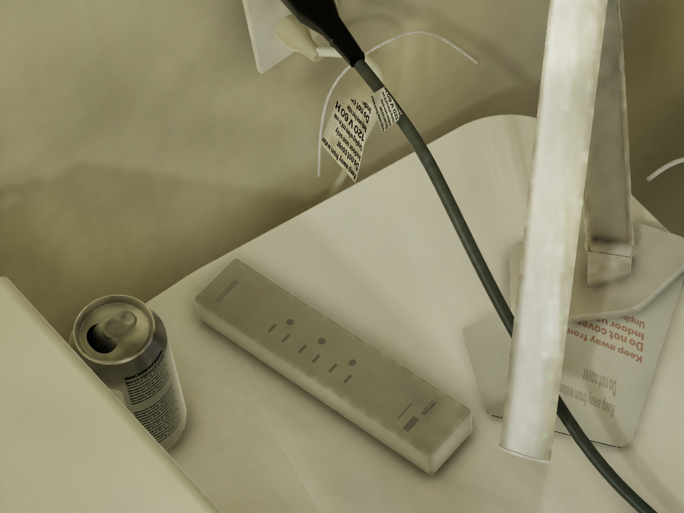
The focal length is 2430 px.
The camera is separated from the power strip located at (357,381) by 1.67 meters.
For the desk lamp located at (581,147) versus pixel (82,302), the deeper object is pixel (82,302).
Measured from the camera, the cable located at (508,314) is 1.58 meters away.
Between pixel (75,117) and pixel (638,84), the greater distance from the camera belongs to pixel (638,84).
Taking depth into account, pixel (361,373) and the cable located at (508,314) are 0.14 meters apart.
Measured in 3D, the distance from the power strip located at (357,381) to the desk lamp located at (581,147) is 0.30 meters.
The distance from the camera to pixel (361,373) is 1.67 meters.
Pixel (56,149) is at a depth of 1.60 meters.
